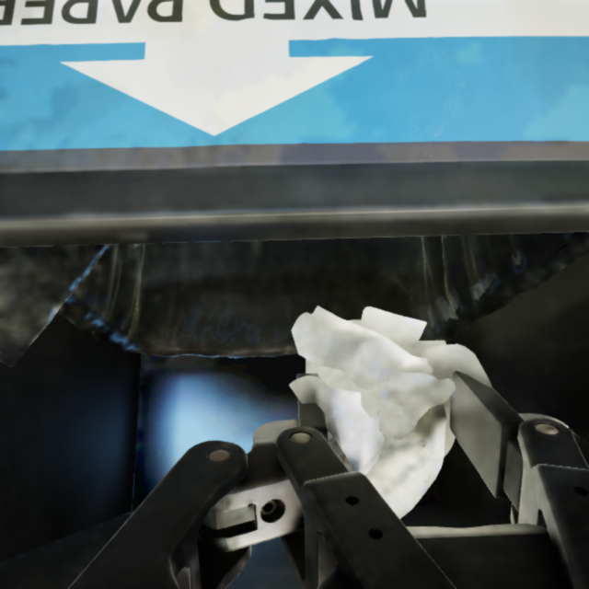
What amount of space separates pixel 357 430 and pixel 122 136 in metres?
0.110

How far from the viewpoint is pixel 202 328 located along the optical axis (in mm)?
555

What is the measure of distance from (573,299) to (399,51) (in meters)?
0.262

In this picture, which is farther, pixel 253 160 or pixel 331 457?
pixel 253 160

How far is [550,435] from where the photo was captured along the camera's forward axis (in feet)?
0.383

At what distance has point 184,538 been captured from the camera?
0.299 ft

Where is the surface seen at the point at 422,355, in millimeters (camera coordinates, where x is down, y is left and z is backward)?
(19, -40, -158)

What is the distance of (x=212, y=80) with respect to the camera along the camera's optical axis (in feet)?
0.526

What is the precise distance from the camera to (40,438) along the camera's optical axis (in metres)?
0.451

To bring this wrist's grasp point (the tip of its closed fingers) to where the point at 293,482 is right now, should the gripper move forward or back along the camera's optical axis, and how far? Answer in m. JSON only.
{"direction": "back", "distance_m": 0.062}

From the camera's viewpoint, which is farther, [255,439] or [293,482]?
[255,439]

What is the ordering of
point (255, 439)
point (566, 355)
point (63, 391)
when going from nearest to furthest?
1. point (255, 439)
2. point (566, 355)
3. point (63, 391)

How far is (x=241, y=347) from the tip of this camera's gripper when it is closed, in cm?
39.7

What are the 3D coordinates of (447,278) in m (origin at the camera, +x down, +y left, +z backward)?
(-0.014, -0.135, -0.450)

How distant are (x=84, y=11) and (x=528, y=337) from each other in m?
0.388

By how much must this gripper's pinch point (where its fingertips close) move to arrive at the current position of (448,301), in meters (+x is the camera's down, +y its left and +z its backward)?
(-0.027, -0.113, -0.303)

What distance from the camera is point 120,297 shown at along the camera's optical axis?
1.502ft

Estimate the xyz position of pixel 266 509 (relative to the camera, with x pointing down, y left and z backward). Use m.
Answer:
(0.049, 0.006, -0.117)

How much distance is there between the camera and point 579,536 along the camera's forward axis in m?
0.080

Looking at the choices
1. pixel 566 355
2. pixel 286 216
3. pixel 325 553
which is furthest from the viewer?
pixel 566 355

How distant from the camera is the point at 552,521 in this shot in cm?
8.6

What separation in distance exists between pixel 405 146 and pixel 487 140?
25 mm

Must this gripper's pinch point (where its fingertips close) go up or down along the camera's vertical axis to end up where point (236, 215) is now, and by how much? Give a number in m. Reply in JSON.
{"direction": "up", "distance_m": 0.057}

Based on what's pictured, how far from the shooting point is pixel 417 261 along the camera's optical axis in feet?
1.776

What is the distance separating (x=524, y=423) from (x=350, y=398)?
42mm

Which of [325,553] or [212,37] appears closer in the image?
[325,553]

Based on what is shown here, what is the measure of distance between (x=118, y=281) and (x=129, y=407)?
0.308 m
